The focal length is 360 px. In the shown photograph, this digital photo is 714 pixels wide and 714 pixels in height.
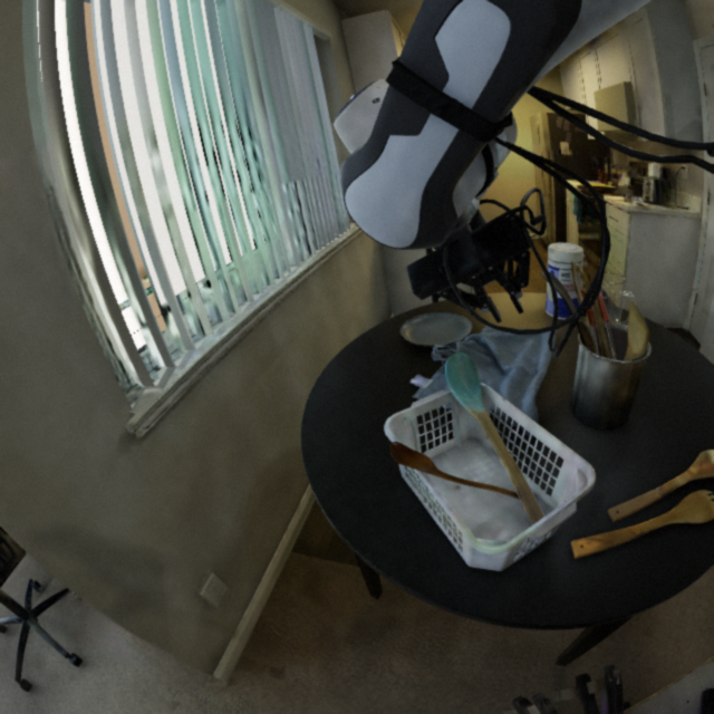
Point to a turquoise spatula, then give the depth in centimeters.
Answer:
(459,369), 58.0 centimeters

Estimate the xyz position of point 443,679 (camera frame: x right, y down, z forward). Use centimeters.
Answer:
(25.6, 95.6, 74.9)

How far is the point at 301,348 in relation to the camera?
1.408 metres

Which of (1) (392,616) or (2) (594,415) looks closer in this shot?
(2) (594,415)

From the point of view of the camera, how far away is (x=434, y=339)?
959 mm

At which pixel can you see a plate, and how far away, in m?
(435,322), 1.042 m

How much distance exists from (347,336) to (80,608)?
1.909m

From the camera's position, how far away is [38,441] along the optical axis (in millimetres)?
448

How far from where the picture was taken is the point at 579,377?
1.890 ft

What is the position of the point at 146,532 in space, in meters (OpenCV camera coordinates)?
(-0.482, 0.403, 0.665)

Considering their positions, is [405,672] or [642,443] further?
[405,672]

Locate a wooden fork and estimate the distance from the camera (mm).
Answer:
(698, 501), 355 mm

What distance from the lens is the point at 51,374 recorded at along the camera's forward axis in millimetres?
484

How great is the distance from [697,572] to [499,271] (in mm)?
528

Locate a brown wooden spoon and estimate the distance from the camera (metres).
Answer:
[425,465], 0.423 metres

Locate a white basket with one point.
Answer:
(456, 507)

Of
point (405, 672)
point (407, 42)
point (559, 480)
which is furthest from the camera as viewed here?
point (405, 672)

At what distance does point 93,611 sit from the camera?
98.2 cm

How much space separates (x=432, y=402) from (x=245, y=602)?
0.994 meters

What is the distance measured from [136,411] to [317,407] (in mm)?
398

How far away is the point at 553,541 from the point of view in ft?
1.357

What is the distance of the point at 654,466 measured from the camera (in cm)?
45.7
